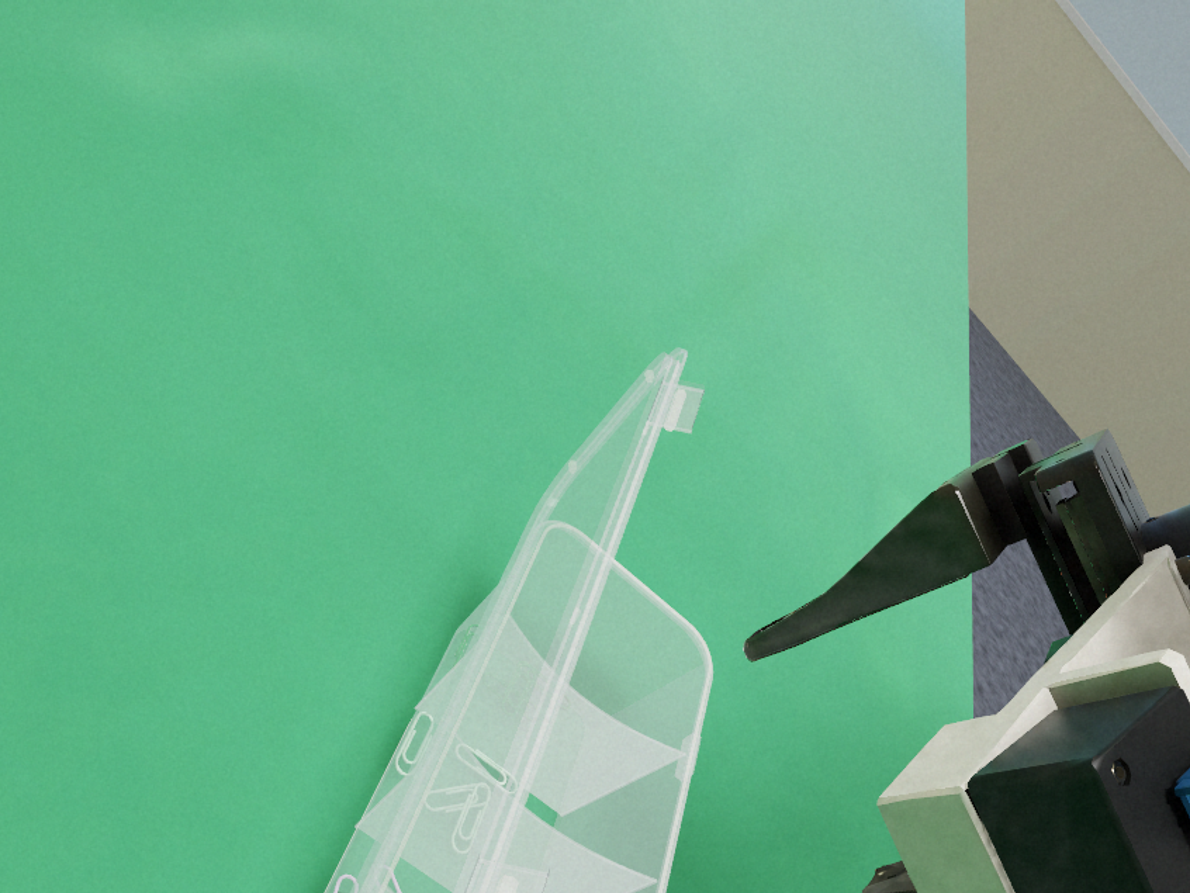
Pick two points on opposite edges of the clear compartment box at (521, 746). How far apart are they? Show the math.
True span ≈ 9.8 cm
Opposite edges: (423, 697), (680, 826)
Span in the image = √((680 - 423)² + (826 - 697)²) = 288 px
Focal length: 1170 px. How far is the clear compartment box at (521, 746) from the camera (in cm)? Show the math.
Distance from the camera = focal length × true span / span in the image = 1170 × 9.8 / 288 = 39.8 cm
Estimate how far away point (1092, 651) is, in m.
0.211
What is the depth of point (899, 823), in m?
0.195
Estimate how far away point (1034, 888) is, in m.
0.179
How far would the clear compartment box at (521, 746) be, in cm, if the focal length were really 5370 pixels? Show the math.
Distance from the camera = focal length × true span / span in the image = 5370 × 9.8 / 288 = 182.7 cm
